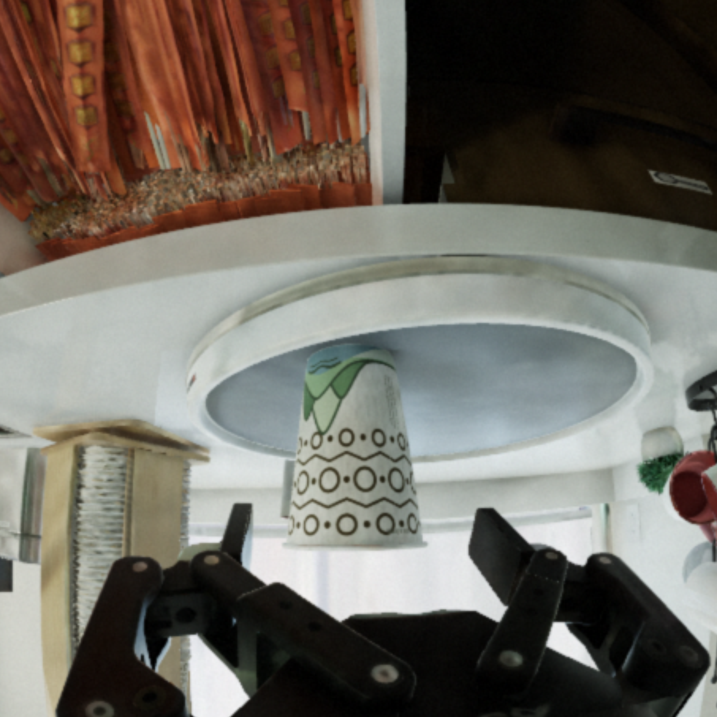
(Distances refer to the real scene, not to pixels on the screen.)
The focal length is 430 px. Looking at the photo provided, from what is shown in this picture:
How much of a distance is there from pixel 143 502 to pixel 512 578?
497 millimetres

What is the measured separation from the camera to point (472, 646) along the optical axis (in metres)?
0.076

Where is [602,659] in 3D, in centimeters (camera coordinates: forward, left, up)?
(8.9, -7.5, -8.3)

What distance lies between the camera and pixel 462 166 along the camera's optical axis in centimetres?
26.2

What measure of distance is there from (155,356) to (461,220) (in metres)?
0.250

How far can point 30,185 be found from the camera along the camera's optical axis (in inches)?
10.94

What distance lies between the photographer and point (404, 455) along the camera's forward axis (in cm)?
24.6

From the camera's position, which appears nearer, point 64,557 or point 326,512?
point 326,512

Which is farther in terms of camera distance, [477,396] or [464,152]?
[477,396]

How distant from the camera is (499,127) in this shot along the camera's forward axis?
0.921 ft

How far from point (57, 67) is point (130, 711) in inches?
12.73

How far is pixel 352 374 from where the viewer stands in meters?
0.254

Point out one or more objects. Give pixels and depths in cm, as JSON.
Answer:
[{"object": "grey tray", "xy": [589, 361], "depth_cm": 30.2}, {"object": "reddish-brown strip", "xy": [135, 7], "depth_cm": 16.9}, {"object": "patterned paper cup", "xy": [336, 442], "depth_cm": 23.5}]

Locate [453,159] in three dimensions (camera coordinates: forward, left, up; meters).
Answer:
(0.292, -0.072, 0.148)

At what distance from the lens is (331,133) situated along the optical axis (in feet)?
0.964

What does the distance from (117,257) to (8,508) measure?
679mm

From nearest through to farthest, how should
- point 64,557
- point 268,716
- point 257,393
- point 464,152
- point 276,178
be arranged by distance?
point 268,716, point 464,152, point 276,178, point 257,393, point 64,557

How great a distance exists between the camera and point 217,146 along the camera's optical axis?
285 millimetres
